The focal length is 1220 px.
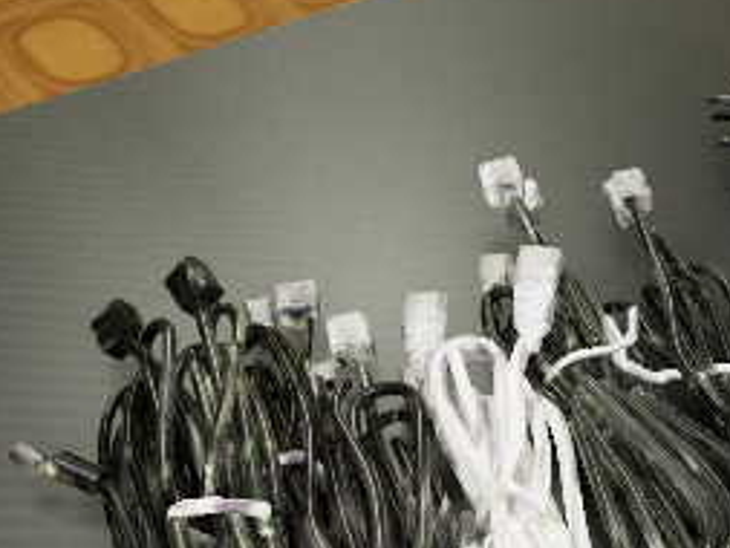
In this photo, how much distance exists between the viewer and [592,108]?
41.8 centimetres

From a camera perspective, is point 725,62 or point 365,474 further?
point 725,62

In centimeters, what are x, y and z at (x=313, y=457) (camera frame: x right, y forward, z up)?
(-1.0, 26.7, -3.9)

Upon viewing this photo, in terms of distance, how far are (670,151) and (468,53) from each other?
0.092m

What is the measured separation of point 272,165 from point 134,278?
0.208 feet

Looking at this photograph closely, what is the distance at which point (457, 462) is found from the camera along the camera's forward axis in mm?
256

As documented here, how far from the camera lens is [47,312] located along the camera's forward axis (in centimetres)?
35.3

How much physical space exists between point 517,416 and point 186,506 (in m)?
0.066

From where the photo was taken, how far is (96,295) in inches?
14.06

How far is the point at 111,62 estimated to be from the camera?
6.083 feet

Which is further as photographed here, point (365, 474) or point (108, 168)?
point (108, 168)

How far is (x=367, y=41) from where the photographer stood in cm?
45.8

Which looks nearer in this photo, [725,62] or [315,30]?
[725,62]

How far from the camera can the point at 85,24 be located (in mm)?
1941

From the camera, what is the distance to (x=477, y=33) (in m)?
0.460

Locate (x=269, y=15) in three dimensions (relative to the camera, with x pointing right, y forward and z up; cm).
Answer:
(-14.3, 194.4, 40.2)

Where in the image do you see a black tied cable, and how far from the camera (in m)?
(356,500), 0.282 m

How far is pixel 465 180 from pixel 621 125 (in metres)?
0.062
